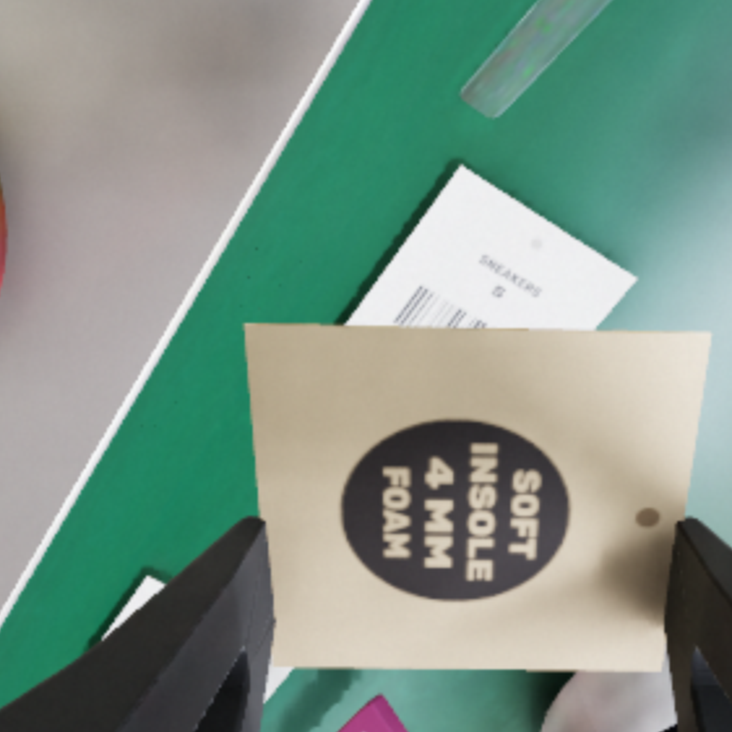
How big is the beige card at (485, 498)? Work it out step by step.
Actual span ≈ 4.8 cm
Opposite edges: (258, 494), (684, 502)
Span in pixels = √((684 - 258)² + (502 - 494)²) = 426 px
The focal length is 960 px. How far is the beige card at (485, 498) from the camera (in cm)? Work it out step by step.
Depth = focal length × actual span / span in pixels = 960 × 4.8 / 426 = 10.8 cm
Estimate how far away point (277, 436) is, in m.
0.10
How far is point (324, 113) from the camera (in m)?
0.19
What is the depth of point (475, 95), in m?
0.19
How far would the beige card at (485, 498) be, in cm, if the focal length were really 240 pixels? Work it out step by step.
Depth = focal length × actual span / span in pixels = 240 × 4.8 / 426 = 2.7 cm
